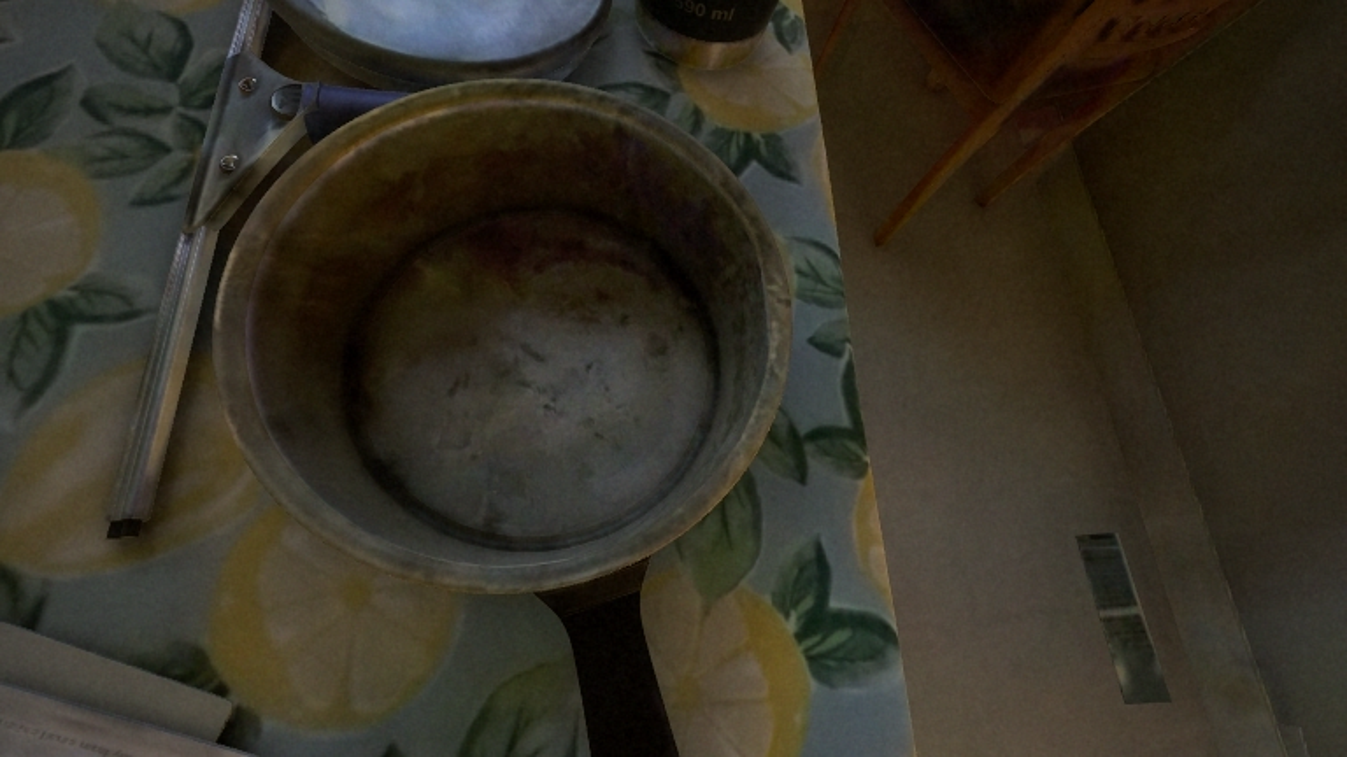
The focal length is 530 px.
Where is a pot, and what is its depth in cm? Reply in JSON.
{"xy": [477, 321], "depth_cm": 21.0}
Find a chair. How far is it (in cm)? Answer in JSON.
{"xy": [1005, 35], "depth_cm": 85.3}
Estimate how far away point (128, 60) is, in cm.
22.7
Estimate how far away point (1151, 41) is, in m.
0.805
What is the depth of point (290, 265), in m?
0.163
